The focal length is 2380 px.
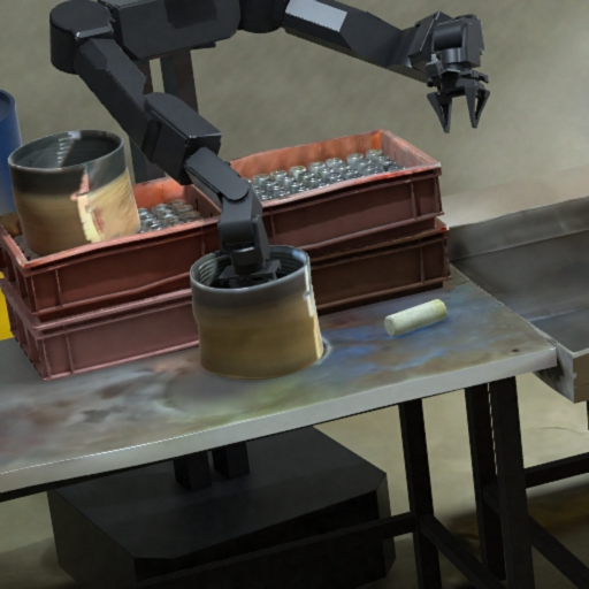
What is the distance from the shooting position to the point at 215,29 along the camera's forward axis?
4.78 m

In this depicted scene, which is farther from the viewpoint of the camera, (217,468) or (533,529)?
(217,468)

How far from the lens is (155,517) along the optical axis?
508.0cm

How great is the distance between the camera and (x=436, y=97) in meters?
4.45

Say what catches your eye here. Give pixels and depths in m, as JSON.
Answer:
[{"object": "bucket", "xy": [282, 322], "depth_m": 4.249}, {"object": "crate", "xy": [351, 277], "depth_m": 4.536}]

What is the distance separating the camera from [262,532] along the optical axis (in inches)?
195.70

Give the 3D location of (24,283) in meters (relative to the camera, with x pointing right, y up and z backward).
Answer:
(-0.498, 0.020, -4.402)

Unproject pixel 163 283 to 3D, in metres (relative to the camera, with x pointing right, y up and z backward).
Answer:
(-0.241, 0.020, -4.391)

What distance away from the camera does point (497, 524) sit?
5.10 m

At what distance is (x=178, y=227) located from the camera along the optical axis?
14.308 ft

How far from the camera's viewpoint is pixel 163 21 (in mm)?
4716

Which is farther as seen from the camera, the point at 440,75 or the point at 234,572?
the point at 234,572

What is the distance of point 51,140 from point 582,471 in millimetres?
1422

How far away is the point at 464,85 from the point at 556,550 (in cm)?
97.5

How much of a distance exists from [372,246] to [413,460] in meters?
0.60

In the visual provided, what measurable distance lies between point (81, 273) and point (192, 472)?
94.1 cm

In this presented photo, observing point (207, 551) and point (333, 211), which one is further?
point (207, 551)

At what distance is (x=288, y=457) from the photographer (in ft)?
17.36
